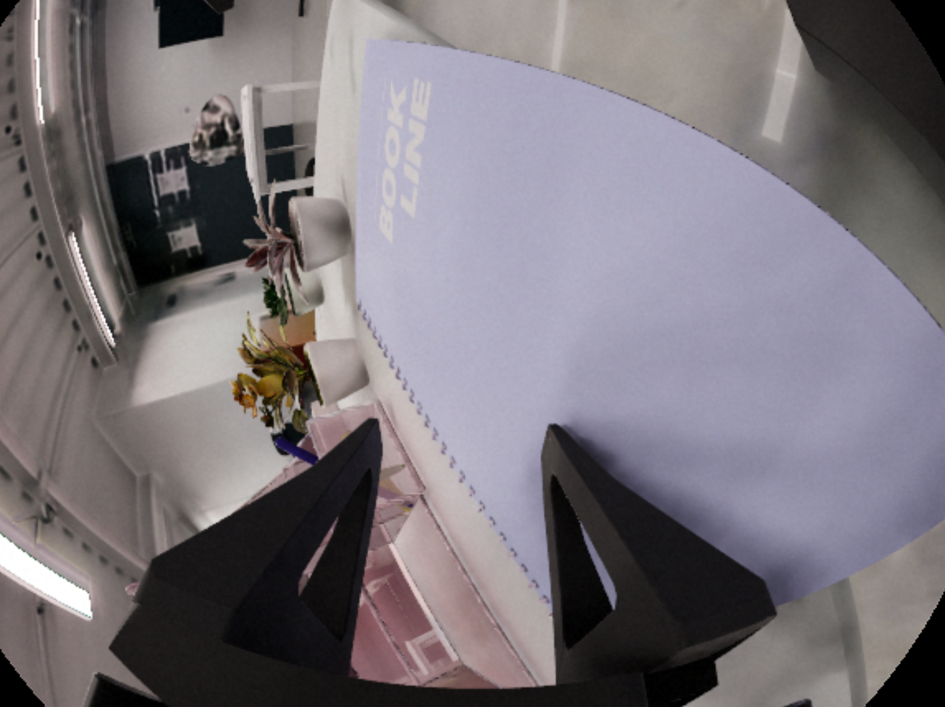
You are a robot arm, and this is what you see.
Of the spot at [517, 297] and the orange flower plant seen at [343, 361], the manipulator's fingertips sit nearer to the spot at [517, 297].
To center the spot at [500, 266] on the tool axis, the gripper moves 1.0cm right and 4.2cm up.
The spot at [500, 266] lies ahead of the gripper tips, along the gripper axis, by 3.0cm.
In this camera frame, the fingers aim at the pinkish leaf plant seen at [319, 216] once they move up.
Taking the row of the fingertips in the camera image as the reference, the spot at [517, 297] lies above it.
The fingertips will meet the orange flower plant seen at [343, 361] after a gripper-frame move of 10.9cm left, 10.4cm down and 19.0cm forward.
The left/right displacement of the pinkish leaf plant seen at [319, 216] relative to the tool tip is 10.8cm left.
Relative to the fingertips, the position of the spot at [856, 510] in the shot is lower.
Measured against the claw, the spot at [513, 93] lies right.
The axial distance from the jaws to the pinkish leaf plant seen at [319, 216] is 18.0cm.
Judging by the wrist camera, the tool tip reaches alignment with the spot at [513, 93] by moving up.
